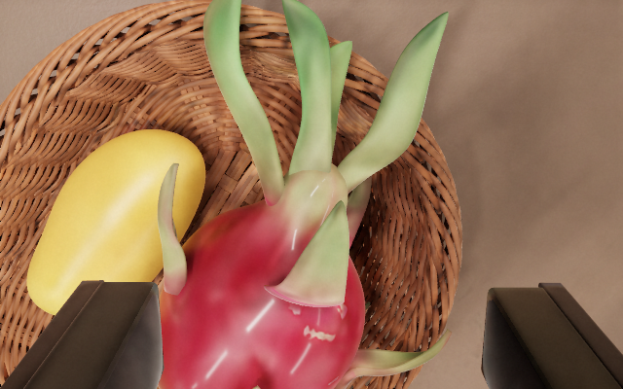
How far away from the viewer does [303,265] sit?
259 mm

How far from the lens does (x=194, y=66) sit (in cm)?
33.2

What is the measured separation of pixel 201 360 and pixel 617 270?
0.839 feet

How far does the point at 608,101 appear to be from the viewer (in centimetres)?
36.6

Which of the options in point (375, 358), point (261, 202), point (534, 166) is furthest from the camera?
point (534, 166)

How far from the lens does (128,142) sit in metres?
0.322

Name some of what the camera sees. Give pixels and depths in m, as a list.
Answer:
- pink dragon fruit (290, 265): 0.284 m

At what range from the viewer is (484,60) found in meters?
0.361

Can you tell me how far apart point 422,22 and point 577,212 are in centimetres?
14.3

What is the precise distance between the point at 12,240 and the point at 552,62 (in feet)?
1.024

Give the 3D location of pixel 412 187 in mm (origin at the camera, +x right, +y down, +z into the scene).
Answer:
(50, -4, 326)

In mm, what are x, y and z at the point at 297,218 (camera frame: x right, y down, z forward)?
(-6, 10, 284)

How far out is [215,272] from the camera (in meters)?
0.290

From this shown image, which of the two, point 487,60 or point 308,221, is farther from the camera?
point 487,60

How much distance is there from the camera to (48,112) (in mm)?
306

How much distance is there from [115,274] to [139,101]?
9.4 centimetres

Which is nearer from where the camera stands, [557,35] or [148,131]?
[148,131]

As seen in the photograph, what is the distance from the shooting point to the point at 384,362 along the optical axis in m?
0.322
